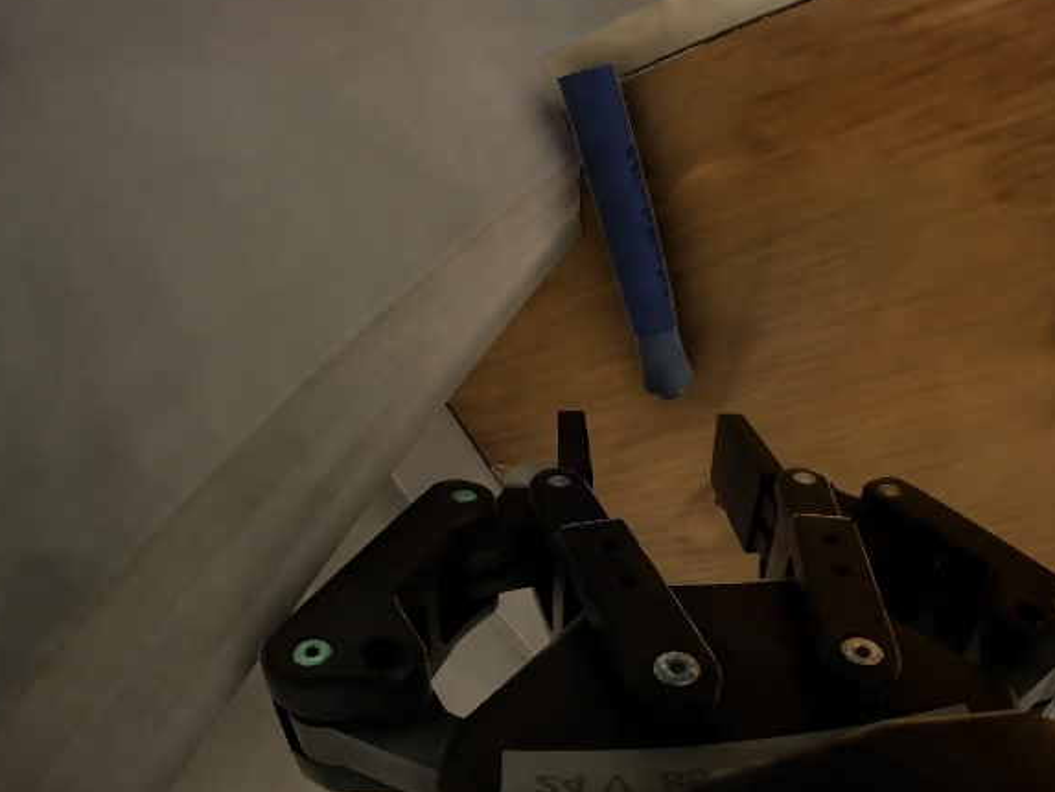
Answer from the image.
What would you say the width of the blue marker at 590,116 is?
Looks like 0.017m.

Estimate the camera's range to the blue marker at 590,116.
Roughly 0.177m.

